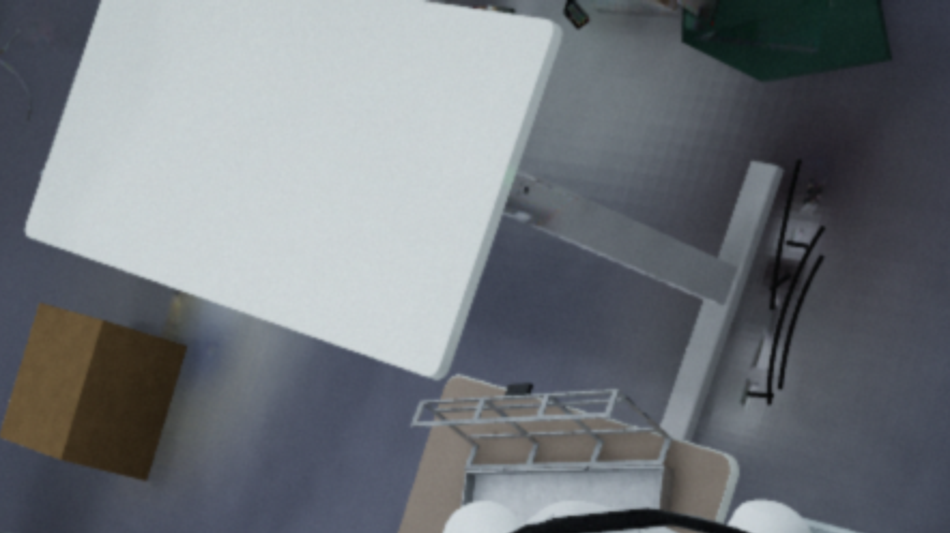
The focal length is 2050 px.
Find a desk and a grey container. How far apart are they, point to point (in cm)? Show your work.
Desk: at (338, 215), depth: about 362.8 cm
Grey container: at (635, 488), depth: about 295.7 cm
Offset in the image plane: about 66.9 cm
Depth offset = 362.8 - 295.7 = 67.1 cm
Total distance = sqrt(offset in the image plane^2 + depth offset^2) = sqrt(66.9^2 + 67.1^2) = 94.8 cm
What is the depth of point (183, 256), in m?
3.913
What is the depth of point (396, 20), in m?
3.636
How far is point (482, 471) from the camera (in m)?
3.143
